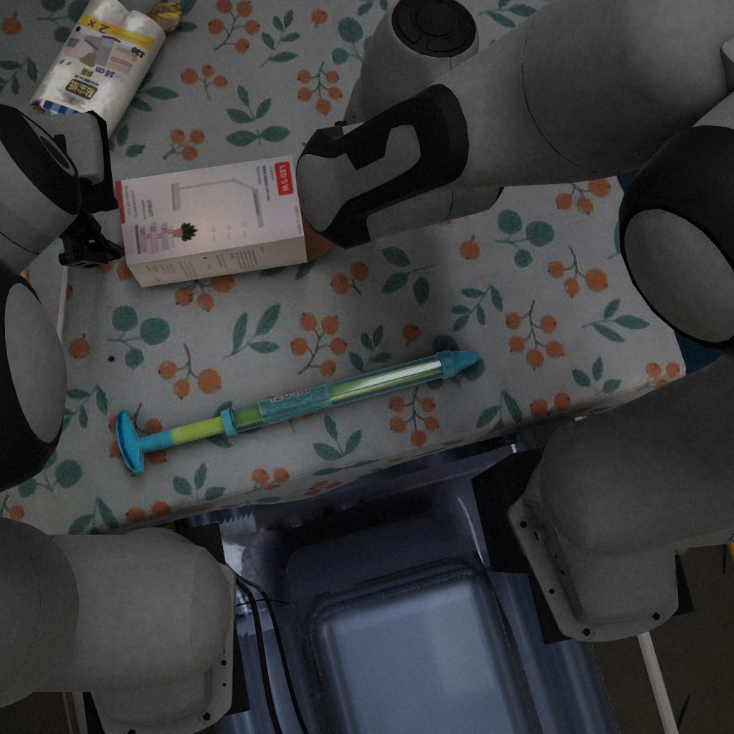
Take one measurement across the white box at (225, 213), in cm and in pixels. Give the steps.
True span ≈ 12.6 cm
Edges: (218, 166), (234, 273)
Span in the image = √((234 - 218)² + (273 - 166)²) = 108 px
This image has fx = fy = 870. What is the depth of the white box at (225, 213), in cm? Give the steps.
Depth = focal length · true span / span in the image = 870 · 12.6 / 108 = 101.5 cm
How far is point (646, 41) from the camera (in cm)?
40.4
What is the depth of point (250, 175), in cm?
98.7
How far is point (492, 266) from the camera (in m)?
1.061
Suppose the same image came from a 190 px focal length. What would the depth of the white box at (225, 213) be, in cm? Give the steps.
Depth = focal length · true span / span in the image = 190 · 12.6 / 108 = 22.2 cm
